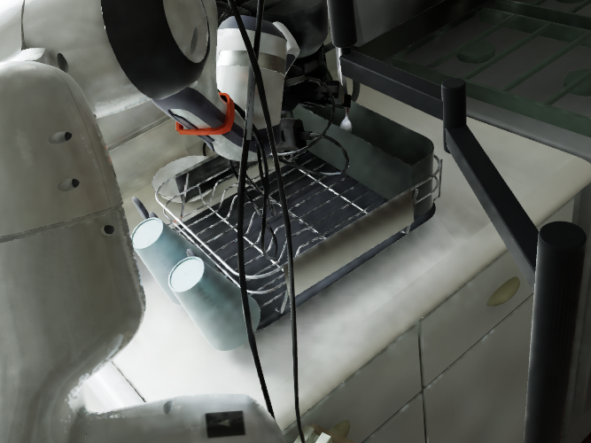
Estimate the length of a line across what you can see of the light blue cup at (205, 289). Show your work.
Actual span ≈ 14.5 cm
Opposite edges: (184, 258), (243, 344)
Apparent span = √((243 − 184)² + (344 − 258)²) = 104 px
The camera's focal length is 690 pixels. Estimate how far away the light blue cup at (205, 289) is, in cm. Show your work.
Distance = focal length × actual span / apparent span = 690 × 14.5 / 104 = 96.2 cm
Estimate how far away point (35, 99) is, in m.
0.42
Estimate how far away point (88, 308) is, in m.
0.43
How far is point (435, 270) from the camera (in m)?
1.04
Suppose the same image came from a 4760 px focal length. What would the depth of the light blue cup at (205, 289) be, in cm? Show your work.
Distance = focal length × actual span / apparent span = 4760 × 14.5 / 104 = 663.7 cm
